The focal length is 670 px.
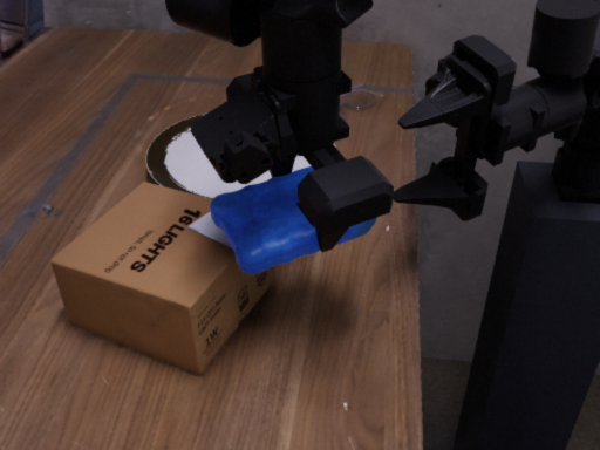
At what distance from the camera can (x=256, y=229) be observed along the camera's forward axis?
0.56m

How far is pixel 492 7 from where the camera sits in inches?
49.35

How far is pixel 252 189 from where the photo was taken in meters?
0.59

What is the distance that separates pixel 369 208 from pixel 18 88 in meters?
0.86

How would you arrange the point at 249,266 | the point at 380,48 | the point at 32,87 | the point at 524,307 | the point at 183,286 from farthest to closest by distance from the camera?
the point at 380,48 > the point at 32,87 > the point at 524,307 > the point at 183,286 > the point at 249,266

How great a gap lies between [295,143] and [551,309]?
0.57 meters

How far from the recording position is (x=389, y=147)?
3.178 feet

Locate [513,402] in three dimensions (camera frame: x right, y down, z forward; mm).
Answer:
(328, 272, 1026)

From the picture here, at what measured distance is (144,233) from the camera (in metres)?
0.65

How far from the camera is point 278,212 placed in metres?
0.57

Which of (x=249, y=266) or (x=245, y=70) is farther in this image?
(x=245, y=70)

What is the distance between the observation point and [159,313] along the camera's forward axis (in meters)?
0.58

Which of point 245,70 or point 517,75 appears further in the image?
point 517,75

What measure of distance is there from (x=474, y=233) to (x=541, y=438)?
58.3cm

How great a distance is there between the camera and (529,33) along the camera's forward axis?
127.2 cm

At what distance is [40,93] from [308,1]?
0.81 meters

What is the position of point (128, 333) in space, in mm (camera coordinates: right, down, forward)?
(-160, 101, 625)
